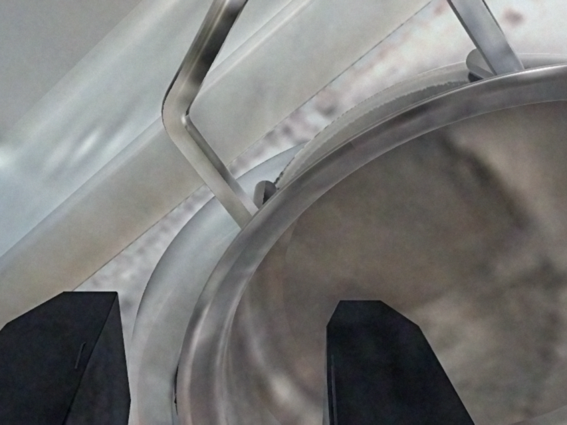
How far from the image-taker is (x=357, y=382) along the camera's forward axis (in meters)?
0.08

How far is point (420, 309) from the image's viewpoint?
4.67 inches

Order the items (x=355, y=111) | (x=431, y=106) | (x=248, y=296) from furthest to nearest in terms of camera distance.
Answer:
(x=248, y=296), (x=355, y=111), (x=431, y=106)

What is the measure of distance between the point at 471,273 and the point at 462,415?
46mm

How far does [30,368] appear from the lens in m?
0.08

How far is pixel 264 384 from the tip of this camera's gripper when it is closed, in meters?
0.03

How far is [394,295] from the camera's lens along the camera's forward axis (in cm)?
11.7

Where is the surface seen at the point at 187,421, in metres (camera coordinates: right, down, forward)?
(-0.013, 0.029, 0.090)

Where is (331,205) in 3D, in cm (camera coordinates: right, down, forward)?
(0.8, -0.1, 10.9)

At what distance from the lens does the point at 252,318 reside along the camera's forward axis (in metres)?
0.12

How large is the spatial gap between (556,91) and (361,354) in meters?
0.04

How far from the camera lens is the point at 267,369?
0.401 ft

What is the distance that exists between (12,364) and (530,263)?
8.3 cm

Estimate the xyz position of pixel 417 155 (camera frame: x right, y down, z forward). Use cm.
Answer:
(2.1, -0.9, 10.4)

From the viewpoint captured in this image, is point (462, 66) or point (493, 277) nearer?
point (462, 66)

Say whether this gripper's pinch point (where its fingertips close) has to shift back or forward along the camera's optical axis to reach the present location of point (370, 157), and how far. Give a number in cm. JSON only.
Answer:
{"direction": "back", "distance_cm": 2.3}

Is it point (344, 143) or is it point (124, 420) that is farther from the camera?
point (124, 420)

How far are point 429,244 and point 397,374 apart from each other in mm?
38

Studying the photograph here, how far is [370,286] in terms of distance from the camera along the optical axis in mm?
116

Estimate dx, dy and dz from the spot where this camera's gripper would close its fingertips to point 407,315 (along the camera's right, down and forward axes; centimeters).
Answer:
(3.1, -0.3, 2.1)

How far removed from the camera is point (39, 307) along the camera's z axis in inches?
3.49

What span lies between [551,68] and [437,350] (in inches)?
2.76

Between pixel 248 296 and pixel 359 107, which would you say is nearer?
pixel 359 107

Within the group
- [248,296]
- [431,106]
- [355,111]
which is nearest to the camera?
[431,106]

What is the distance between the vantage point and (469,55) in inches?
3.28

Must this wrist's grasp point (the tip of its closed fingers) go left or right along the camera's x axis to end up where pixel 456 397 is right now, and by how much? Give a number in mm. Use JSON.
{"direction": "right", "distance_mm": 29}
